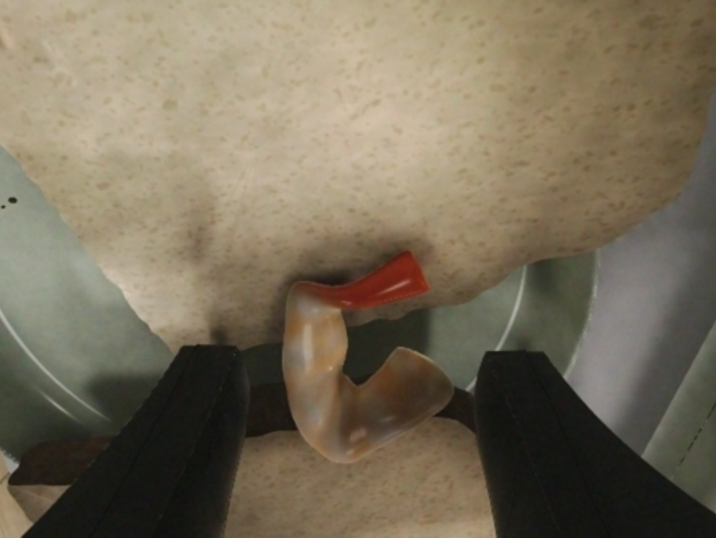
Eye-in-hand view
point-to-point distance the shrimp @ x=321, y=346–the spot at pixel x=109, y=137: 6.1 centimeters.
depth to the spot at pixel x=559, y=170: 10.6 centimeters.
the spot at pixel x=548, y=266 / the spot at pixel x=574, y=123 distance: 6.1 centimeters.
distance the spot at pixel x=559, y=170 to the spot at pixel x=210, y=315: 8.9 centimeters.
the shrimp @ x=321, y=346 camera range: 13.0 centimeters.
